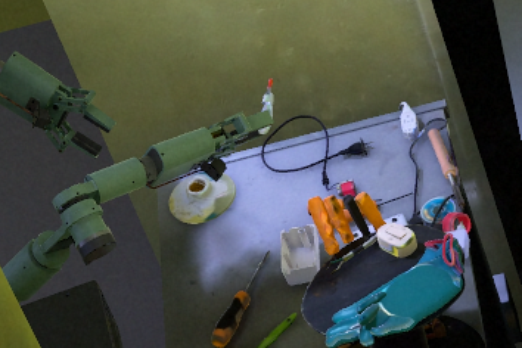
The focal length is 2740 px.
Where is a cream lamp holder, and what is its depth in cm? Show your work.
Pixel: (186, 207)
Edges: (169, 198), (234, 198)
Size in the image = 234 - 169 = 65 px
True size ≈ 11.3 cm
Distance from the camera = focal length * true size / size in the image = 2740 * 11.3 / 65 = 476.3 cm
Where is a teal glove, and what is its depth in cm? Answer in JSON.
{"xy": [395, 313], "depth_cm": 391.3}
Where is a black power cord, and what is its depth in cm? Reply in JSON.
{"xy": [360, 149], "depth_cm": 448.7}
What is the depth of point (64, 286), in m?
5.674
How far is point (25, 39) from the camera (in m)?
6.294
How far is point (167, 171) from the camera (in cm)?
407.2
